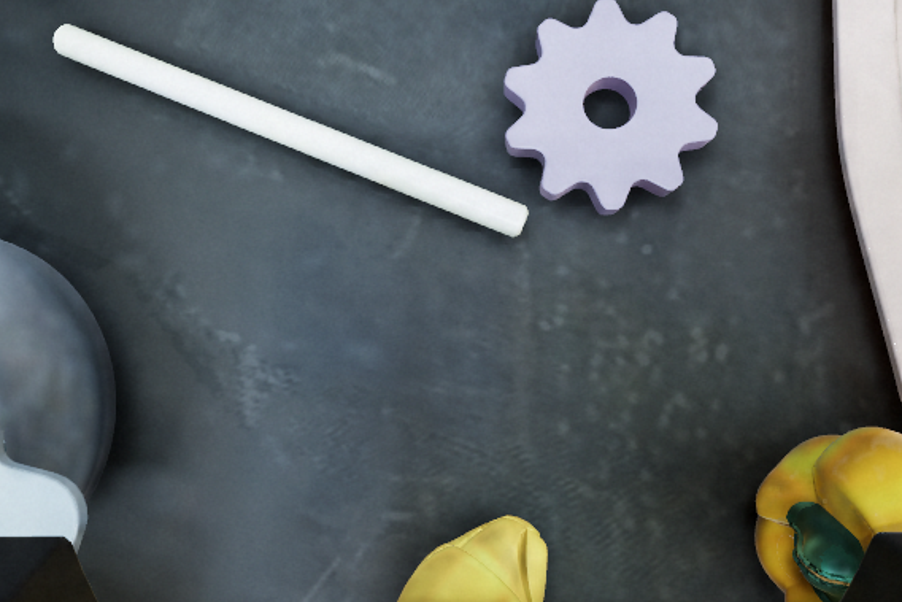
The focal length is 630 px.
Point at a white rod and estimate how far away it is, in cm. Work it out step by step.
Location: (472, 202)
Endpoints: (54, 35), (523, 223)
Size in the image = sqrt((523 - 54)^2 + (223 - 35)^2) = 505 px
Physical size: about 13.9 cm
Distance from the camera = focal length * physical size / size in the image = 630 * 13.9 / 505 = 17.3 cm
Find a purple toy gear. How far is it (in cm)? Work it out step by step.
Location: (596, 64)
Endpoints: (519, 109), (696, 103)
Size in the image = sqrt((696 - 519)^2 + (109 - 103)^2) = 177 px
Physical size: about 4.4 cm
Distance from the camera = focal length * physical size / size in the image = 630 * 4.4 / 177 = 15.7 cm
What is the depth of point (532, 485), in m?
0.163
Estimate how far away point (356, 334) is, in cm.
17.0
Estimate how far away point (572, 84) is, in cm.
15.8
